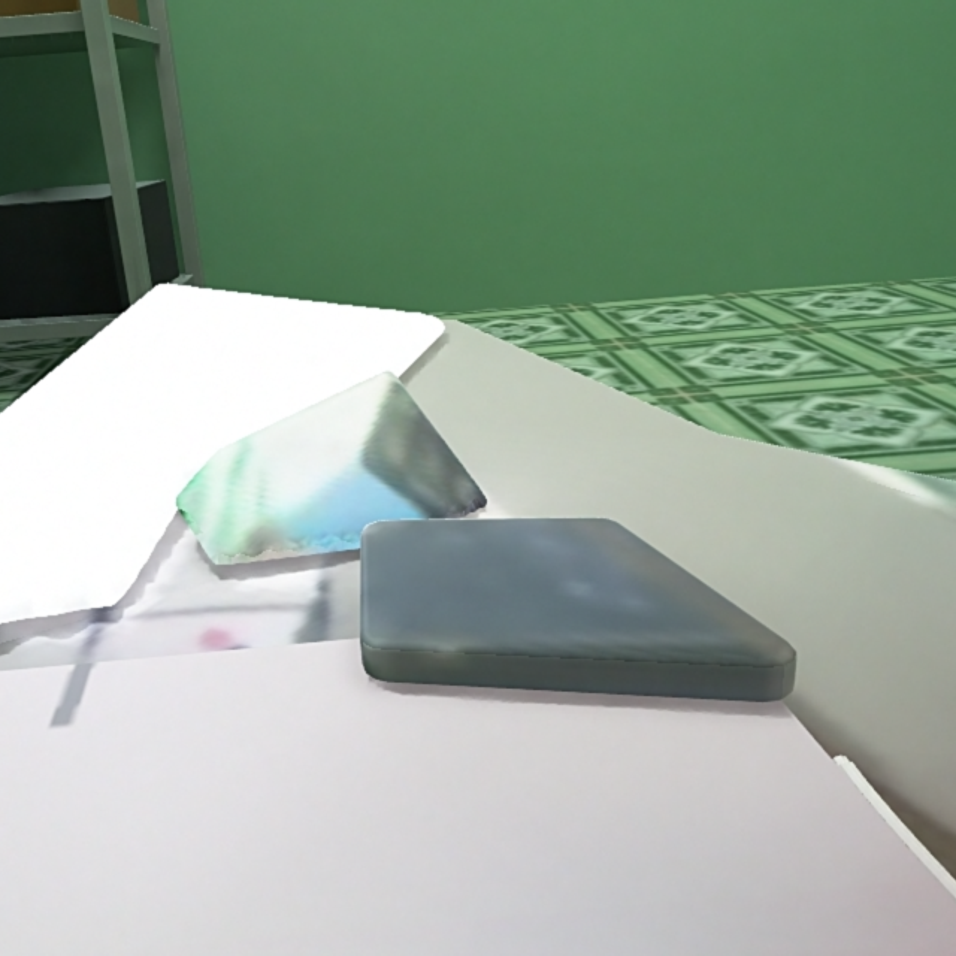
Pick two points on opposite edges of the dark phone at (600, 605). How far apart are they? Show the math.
Actual size ≈ 10.1 cm
Opposite edges: (360, 592), (746, 613)
Size in pixels = √((746 - 360)² + (613 - 592)²) = 387 px
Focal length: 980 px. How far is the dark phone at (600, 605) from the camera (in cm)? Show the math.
Depth = focal length × actual size / size in pixels = 980 × 10.1 / 387 = 25.6 cm
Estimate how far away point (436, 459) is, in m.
0.40
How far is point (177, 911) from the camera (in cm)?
18.3
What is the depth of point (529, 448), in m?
0.45
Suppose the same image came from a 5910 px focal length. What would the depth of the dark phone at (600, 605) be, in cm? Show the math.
Depth = focal length × actual size / size in pixels = 5910 × 10.1 / 387 = 154.2 cm
